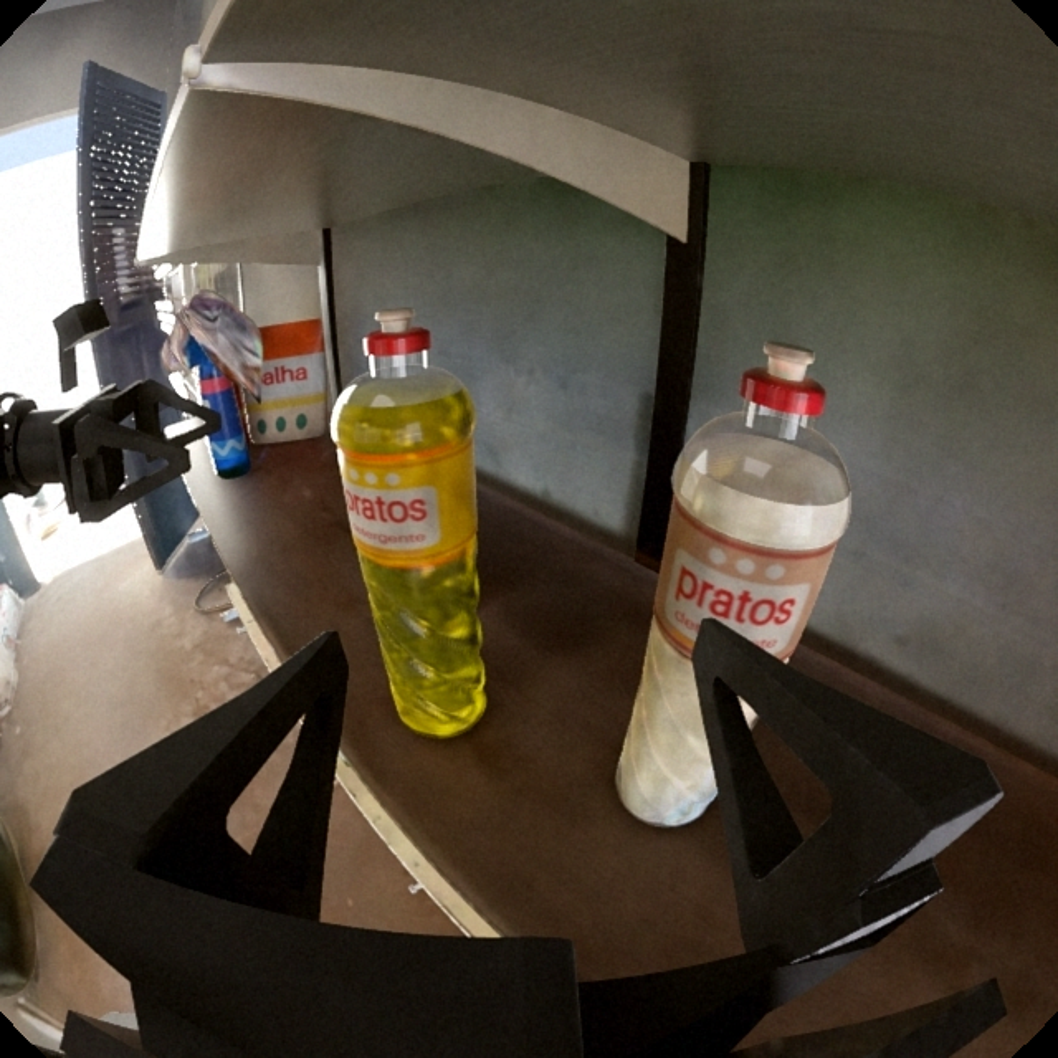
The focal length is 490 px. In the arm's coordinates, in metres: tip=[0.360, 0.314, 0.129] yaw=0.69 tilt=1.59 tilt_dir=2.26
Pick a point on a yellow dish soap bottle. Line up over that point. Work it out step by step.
Yellow dish soap bottle: pixel (425, 425)
Spot straight below the gripper: (521, 881)
Gap right in the image ≈ -0.034 m
Gap up in the image ≈ 0.094 m
Image right, in the arm's axes = (cos(yaw), sin(yaw)) = (cos(0.69), sin(0.69)) = (0.771, 0.637)
Image up, in the arm's axes = (-sin(yaw), cos(yaw)) = (-0.637, 0.771)
Move = gap right * image right + gap up * image up = -0.034 * (0.771, 0.637) + 0.094 * (-0.637, 0.771) = (-0.086, 0.051) m
New position = tip + move = (0.360, 0.314) + (-0.086, 0.051) = (0.274, 0.365) m
Distance to move = sqrt((-0.086)^2 + 0.051^2) = 0.100 m
Lined up before moving (within 0.02 m)? 0.100 >= 0.02, so no
